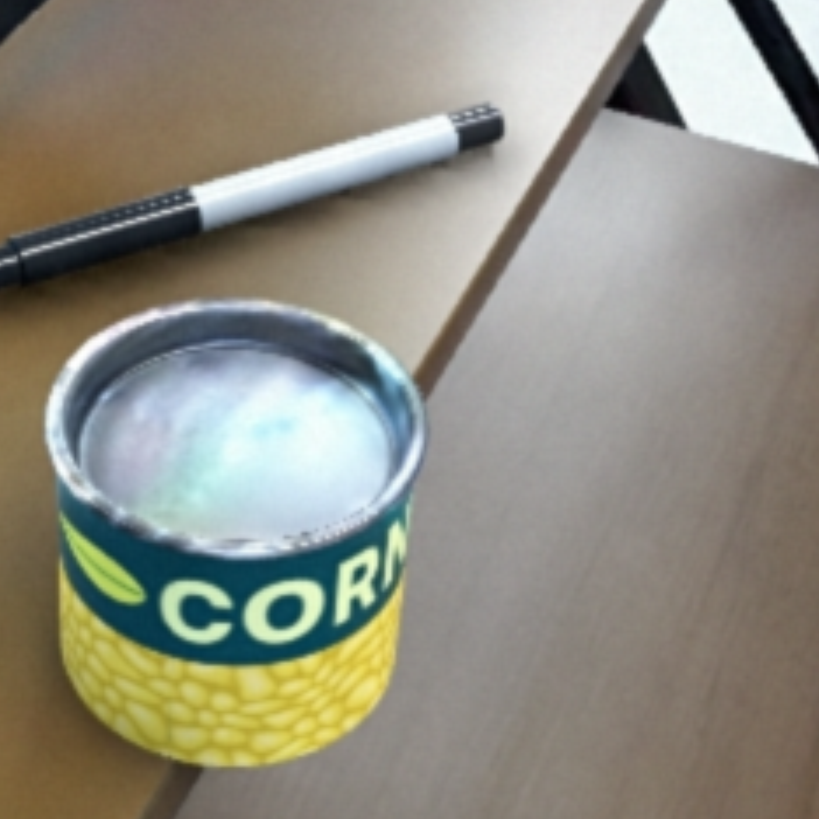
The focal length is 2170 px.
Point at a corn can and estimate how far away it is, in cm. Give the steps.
Location: (278, 631)
Edge pixels: (238, 297), (238, 765)
Size in pixels = 765 − 297 = 468 px
Actual size ≈ 8.4 cm
Depth = focal length × actual size / size in pixels = 2170 × 8.4 / 468 = 38.9 cm
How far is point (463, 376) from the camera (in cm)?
67.0
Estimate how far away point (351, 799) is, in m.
0.541
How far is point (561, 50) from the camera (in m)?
0.577
